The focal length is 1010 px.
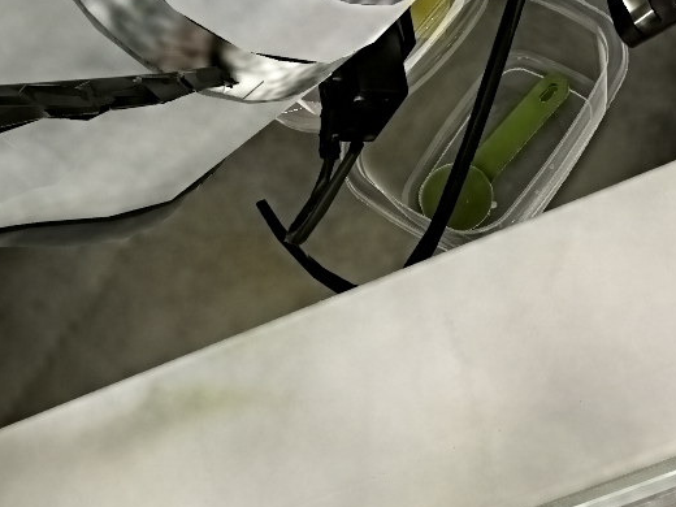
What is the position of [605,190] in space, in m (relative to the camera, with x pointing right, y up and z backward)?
(0.086, 0.020, -0.319)

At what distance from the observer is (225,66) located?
0.231 metres

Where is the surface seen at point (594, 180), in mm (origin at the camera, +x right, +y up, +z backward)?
(145, 41, -564)

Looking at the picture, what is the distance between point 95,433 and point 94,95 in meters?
0.199

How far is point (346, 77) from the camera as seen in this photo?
14.41 inches

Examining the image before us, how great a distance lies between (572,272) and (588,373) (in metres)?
0.032

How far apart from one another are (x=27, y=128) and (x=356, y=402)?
13.3 centimetres

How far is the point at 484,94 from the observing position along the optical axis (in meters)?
0.334

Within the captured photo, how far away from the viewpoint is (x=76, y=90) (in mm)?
171

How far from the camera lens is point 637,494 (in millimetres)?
491

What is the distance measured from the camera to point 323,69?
0.246 metres

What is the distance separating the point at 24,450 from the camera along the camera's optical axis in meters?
0.359

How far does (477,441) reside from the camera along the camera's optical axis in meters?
0.309

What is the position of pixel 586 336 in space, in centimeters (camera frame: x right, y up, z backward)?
(7.6, -2.5, -30.8)

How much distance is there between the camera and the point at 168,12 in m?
0.218

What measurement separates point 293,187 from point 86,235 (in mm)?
333

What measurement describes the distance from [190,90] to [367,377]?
5.52 inches

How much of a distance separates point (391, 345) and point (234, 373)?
55mm
